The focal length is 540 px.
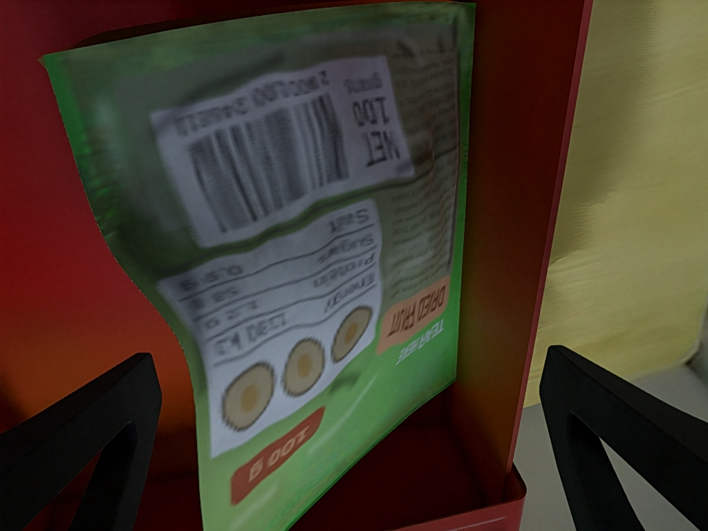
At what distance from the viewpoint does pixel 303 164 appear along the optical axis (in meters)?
0.12

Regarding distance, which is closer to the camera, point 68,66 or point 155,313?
point 68,66

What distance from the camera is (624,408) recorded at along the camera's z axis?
0.09 meters

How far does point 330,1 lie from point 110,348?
144 millimetres

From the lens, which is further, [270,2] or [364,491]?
[364,491]

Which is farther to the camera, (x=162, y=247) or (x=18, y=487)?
(x=162, y=247)

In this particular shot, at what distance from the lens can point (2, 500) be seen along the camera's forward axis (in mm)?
68

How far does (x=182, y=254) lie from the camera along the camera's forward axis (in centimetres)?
11.0

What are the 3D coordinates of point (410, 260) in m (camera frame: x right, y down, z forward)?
(0.017, -0.002, 0.167)

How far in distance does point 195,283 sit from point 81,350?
11.2cm

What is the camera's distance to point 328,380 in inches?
6.22

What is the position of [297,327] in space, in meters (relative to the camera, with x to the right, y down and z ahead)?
(-0.015, 0.016, 0.139)

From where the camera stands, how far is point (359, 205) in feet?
0.45

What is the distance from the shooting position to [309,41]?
120 millimetres

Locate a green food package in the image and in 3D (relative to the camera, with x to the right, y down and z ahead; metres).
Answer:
[328, 248], at (-0.006, -0.004, 0.136)

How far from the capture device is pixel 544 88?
0.13 m

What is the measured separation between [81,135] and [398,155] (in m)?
0.08

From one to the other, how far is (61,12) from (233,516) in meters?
0.15
